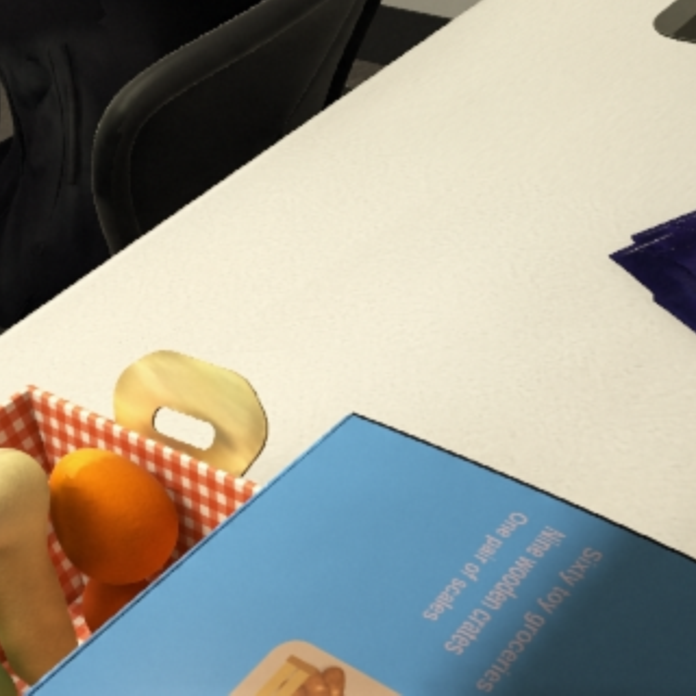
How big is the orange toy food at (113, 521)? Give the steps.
True size ≈ 6.0 cm
Edges: (56, 464), (159, 567)
Size in the image = √((159 - 56)² + (567 - 464)²) = 146 px
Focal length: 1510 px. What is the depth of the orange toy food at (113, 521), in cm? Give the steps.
Depth = focal length · true size / size in the image = 1510 · 6.0 / 146 = 62.1 cm
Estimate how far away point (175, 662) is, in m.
0.438
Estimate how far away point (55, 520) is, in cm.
62.3
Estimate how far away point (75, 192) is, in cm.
121.3
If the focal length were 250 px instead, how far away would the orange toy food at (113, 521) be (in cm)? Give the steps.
Depth = focal length · true size / size in the image = 250 · 6.0 / 146 = 10.3 cm
